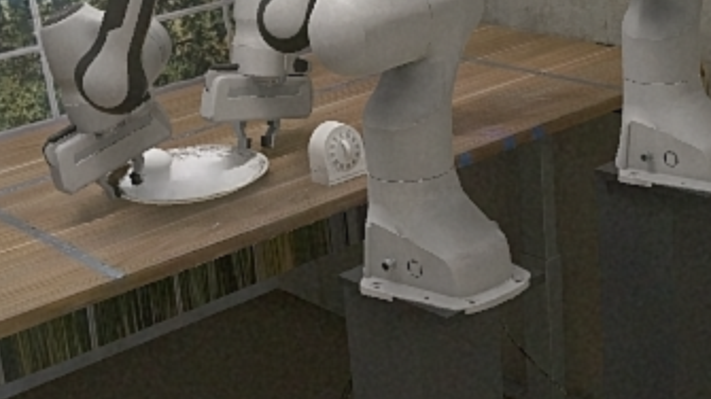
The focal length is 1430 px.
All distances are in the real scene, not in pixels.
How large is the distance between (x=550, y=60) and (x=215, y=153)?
756 mm

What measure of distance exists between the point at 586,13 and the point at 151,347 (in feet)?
5.02

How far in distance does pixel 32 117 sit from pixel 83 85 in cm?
70.0

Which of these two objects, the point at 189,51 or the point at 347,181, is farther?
the point at 189,51

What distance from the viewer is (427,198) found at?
1.75m

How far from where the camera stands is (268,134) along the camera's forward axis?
7.633 feet

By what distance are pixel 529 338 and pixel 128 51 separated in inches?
59.88

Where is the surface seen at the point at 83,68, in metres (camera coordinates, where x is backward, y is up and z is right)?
(-1.937, 0.178, -0.370)

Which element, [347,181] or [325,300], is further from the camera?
[325,300]

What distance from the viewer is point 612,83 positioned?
101.21 inches

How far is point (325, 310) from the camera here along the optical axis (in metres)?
3.85

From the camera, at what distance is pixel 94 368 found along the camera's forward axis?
364.4 centimetres

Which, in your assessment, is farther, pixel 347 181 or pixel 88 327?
pixel 88 327

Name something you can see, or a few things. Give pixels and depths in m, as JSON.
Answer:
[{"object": "white timer", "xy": [338, 141], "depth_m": 2.178}]

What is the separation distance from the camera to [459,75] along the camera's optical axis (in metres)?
2.71

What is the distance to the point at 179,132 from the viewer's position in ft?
8.26

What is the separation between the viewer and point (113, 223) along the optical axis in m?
2.11

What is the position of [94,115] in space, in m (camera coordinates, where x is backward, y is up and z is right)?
(-2.062, 0.121, -0.378)
